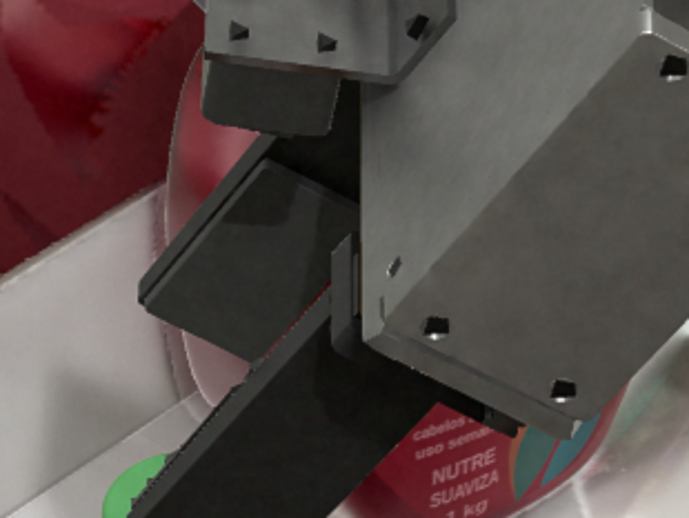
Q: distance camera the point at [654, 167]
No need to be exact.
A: 72 cm
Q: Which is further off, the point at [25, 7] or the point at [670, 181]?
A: The point at [25, 7]
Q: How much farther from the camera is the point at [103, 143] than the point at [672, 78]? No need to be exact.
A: 42 cm
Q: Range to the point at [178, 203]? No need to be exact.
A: 113 cm
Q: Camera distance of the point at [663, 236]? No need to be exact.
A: 73 cm
